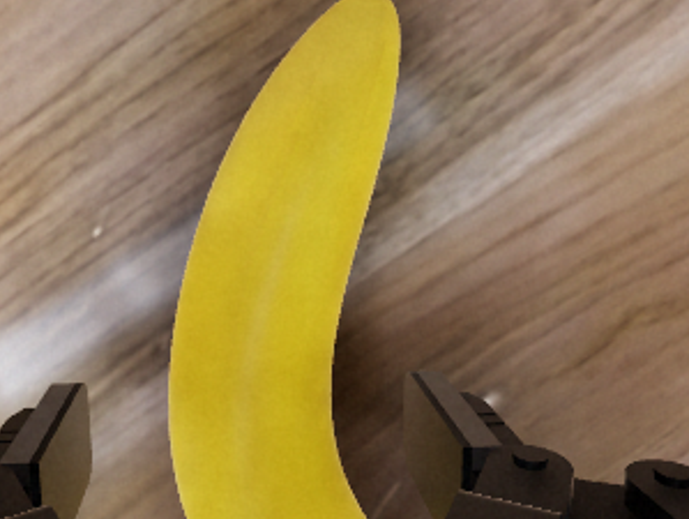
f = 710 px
please estimate depth for the yellow toy banana located at (296, 241)
Options: 202 millimeters | 98 millimeters | 141 millimeters

141 millimeters

Note to self: check how much farther the point at (33, 340) is from the camera than the point at (459, 420).
Options: 20 millimeters | 150 millimeters | 39 millimeters | 77 millimeters

39 millimeters

More than 200 millimeters between the camera and the point at (109, 213)?
Options: No | Yes

No

What is the distance between the camera and the point at (611, 236)?
Options: 352 millimeters | 186 millimeters

186 millimeters

